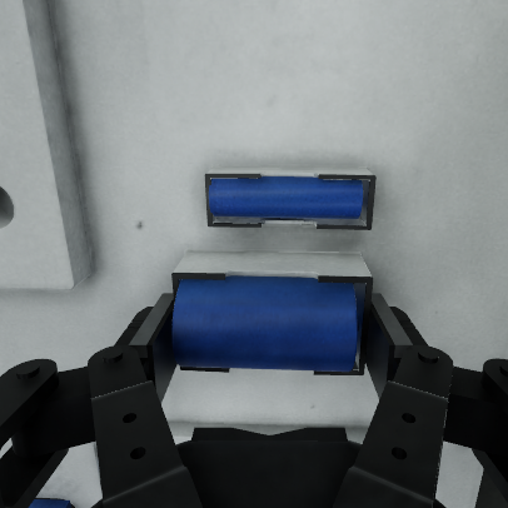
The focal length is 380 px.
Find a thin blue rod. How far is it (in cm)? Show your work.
Location: (335, 193)
Edge pixels: (208, 197), (362, 197)
Span in the image = 362 - 208 = 154 px
Physical span: about 4.9 cm
Depth = focal length * physical span / span in the image = 380 * 4.9 / 154 = 12.1 cm
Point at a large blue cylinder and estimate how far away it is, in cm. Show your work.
Location: (215, 317)
Edge pixels: (172, 319), (358, 325)
Span in the image = sqrt((358 - 172)^2 + (325 - 319)^2) = 186 px
Physical span: about 5.8 cm
Depth = focal length * physical span / span in the image = 380 * 5.8 / 186 = 11.8 cm
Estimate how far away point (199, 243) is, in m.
0.14
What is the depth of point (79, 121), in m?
0.13
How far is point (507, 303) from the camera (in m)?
0.15
